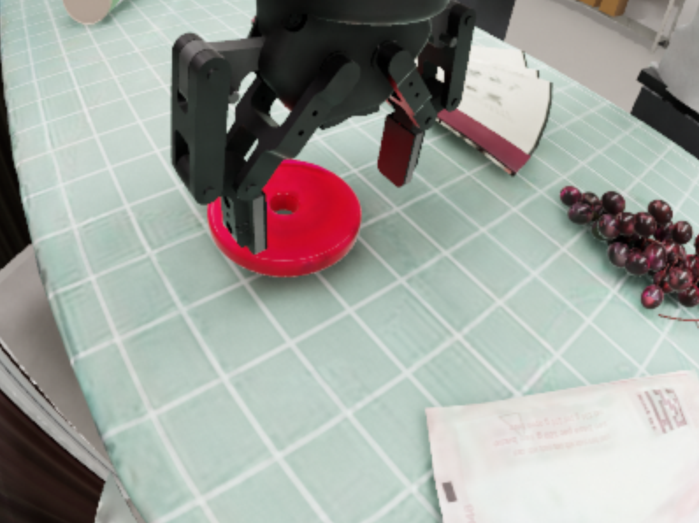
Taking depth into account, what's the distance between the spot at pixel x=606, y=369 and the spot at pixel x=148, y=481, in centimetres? approx 24.8 centimetres
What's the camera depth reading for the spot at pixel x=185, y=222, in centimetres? Depth: 28.6 centimetres.
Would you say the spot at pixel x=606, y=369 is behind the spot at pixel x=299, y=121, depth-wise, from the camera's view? Yes
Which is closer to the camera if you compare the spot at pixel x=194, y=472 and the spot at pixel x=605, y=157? Pretty sure it's the spot at pixel x=194, y=472.
